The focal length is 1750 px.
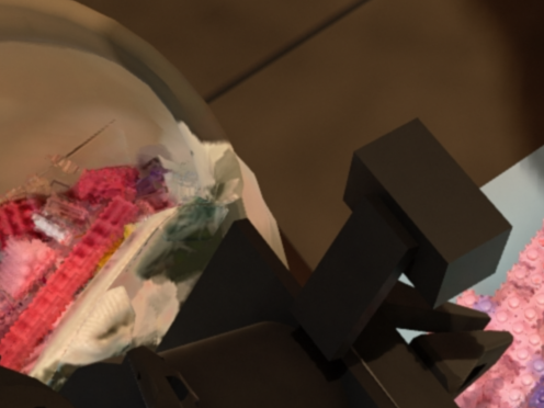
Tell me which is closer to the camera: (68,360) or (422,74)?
(68,360)

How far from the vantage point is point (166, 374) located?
0.467 metres

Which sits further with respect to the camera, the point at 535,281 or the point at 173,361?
the point at 535,281

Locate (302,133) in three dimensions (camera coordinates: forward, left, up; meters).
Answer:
(1.573, -0.027, 0.064)

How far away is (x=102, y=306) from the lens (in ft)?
2.145

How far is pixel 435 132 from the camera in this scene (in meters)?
1.559

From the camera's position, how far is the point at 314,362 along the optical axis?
0.511 metres

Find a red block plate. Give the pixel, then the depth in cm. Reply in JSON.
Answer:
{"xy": [32, 328], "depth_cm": 87.8}

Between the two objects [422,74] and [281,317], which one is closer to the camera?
[281,317]

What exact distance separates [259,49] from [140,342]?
921 mm

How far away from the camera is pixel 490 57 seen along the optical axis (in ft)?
5.206

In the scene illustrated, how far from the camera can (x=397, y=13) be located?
161.7 cm

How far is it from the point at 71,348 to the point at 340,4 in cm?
102.0

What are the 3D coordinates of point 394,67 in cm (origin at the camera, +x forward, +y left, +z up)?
(159.3, -11.1, 12.4)

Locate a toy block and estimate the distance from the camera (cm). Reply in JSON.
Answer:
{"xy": [71, 215], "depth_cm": 90.6}

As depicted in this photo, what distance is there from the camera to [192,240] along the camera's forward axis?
677mm

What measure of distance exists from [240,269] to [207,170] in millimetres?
166

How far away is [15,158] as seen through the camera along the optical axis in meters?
0.922

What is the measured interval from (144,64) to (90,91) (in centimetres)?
12.6
